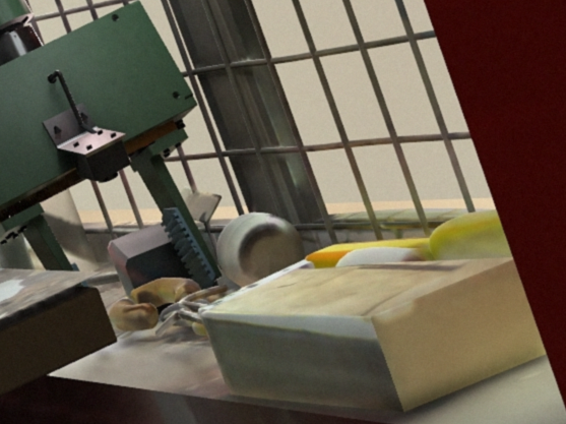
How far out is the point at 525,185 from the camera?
2.592 ft

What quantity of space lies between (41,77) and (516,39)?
57.0 centimetres

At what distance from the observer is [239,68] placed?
1297 mm

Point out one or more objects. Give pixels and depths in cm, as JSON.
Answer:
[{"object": "pale yellow box", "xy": [377, 349], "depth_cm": 95.3}]

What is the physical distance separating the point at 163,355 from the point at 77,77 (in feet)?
0.573

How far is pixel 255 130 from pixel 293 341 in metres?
0.314

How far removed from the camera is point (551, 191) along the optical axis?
77.8 centimetres

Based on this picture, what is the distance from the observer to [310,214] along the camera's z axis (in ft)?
4.265

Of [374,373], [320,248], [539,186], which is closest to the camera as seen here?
[539,186]

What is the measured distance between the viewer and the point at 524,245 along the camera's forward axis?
0.806m

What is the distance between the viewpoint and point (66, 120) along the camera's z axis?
1286 millimetres

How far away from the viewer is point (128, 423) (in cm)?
120.7

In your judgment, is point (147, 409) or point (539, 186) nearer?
point (539, 186)

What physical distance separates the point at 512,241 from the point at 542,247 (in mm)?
17

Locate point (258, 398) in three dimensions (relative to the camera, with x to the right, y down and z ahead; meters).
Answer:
(-0.011, 0.087, 1.067)

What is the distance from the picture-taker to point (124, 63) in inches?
51.55

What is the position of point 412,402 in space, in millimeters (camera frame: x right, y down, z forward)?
(54, 79, 955)

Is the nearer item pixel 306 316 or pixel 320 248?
pixel 306 316
